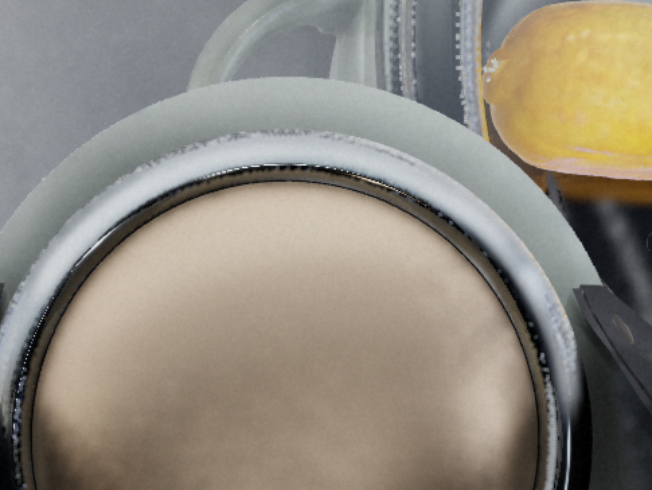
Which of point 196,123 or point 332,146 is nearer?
point 332,146

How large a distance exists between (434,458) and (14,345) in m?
0.031

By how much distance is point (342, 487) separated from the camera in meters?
0.062

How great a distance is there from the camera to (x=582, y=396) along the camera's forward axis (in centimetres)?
6.6

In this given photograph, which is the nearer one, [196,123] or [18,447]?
[18,447]

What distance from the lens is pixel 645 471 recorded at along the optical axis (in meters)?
0.062

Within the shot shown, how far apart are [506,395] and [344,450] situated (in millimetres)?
12

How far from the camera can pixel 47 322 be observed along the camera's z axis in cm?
6.5

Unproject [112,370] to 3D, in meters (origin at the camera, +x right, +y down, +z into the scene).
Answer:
(-0.015, 0.009, 0.063)

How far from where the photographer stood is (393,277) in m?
0.065

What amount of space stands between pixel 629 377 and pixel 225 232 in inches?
1.22

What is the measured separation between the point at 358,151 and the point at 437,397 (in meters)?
0.019

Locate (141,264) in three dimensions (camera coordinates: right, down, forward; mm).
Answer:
(-13, 1, 65)

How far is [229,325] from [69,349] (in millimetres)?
12

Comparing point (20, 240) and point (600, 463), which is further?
point (20, 240)

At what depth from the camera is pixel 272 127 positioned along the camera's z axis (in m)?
0.093

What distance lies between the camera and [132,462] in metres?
0.062

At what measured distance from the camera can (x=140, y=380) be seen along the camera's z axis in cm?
6.2

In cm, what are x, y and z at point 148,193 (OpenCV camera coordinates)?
(-1.3, -0.4, 6.6)

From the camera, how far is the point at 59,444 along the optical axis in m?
0.063
